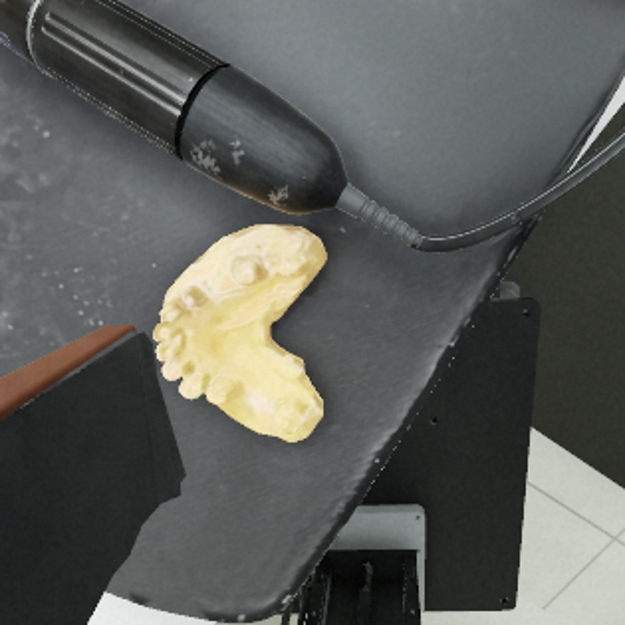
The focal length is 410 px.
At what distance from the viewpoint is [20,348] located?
17.4 centimetres

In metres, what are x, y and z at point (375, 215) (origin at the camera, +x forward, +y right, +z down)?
(0.114, 0.021, -0.029)

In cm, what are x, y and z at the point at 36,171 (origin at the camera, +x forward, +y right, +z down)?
(15.1, -8.3, -4.7)

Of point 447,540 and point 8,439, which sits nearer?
point 8,439

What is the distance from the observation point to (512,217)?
0.351ft

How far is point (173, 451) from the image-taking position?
0.227 ft

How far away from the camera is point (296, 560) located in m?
0.18

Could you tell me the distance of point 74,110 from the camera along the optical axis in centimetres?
14.2

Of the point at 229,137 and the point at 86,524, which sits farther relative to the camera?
the point at 229,137

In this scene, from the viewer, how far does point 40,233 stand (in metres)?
0.16

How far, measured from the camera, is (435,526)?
2.034 feet

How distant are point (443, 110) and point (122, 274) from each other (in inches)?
4.76

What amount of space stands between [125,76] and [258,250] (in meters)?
0.05

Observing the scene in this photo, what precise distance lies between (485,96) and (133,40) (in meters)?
0.10

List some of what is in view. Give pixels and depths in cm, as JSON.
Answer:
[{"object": "yellow dental cast", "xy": [209, 298], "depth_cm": 13.7}, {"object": "rotary handpiece", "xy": [306, 179], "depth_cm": 10.7}]

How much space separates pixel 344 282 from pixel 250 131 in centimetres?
5.8

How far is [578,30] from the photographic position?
104 millimetres

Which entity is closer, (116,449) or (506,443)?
(116,449)
